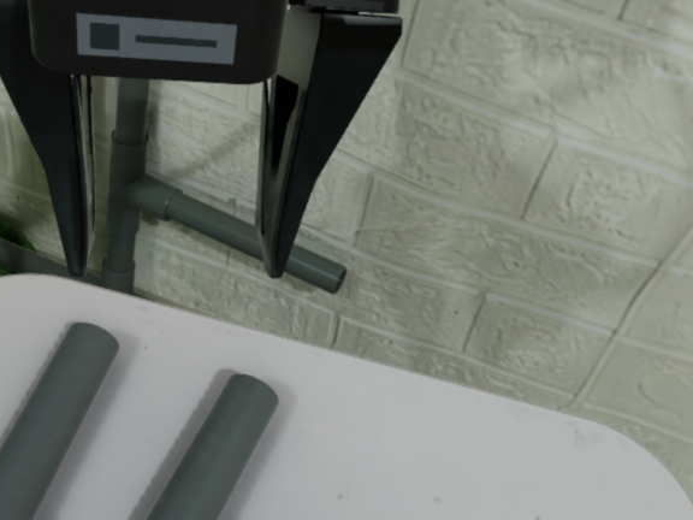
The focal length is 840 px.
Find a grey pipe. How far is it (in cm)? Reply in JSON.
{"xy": [207, 459], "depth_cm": 35.5}
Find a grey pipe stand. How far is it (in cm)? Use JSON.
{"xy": [131, 122], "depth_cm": 59.6}
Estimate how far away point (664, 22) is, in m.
0.426
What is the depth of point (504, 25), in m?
0.458
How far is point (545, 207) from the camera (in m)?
0.526
